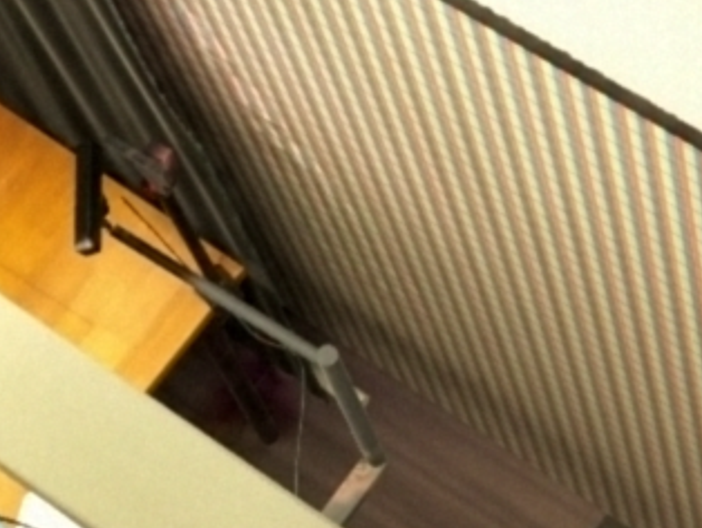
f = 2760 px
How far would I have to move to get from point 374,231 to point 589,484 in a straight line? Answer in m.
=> 0.79
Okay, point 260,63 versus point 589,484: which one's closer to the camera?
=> point 260,63
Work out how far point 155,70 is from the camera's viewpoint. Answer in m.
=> 4.41
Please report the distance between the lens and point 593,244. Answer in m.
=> 3.70
